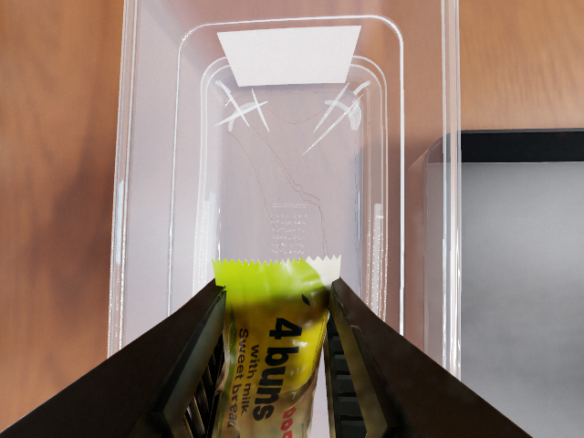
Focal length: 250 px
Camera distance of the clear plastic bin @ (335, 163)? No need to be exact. Estimated at 8 in.
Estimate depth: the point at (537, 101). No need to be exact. Its depth is about 8 in.
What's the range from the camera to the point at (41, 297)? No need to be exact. 8 in from the camera.
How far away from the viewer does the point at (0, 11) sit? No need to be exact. That's 9 in.
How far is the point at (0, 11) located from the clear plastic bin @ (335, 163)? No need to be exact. Looks like 14 in.
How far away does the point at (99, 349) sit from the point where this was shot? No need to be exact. Roughly 8 in from the viewpoint.
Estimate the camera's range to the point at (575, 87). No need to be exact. The point at (575, 87) sits about 8 in away.
